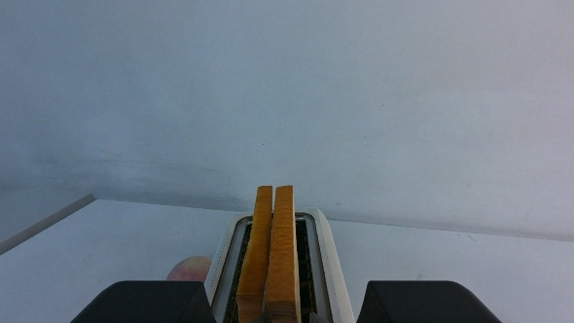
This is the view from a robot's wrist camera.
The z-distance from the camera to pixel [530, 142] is 342 millimeters.
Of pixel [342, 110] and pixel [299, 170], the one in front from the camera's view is pixel [342, 110].
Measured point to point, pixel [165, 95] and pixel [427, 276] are 602 millimeters apart.
